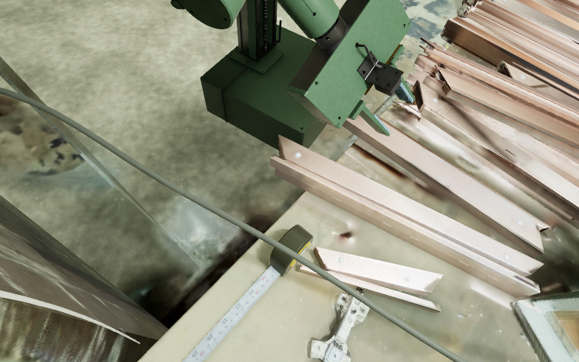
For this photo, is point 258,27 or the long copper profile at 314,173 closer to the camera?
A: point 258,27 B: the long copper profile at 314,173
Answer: B
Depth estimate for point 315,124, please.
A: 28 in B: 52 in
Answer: B
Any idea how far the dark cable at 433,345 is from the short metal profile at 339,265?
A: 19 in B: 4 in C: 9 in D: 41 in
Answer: C
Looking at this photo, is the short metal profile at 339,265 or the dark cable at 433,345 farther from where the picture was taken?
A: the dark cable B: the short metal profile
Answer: B
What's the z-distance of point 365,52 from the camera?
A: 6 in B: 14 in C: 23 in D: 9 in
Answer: B
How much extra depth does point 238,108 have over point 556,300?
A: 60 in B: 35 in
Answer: B
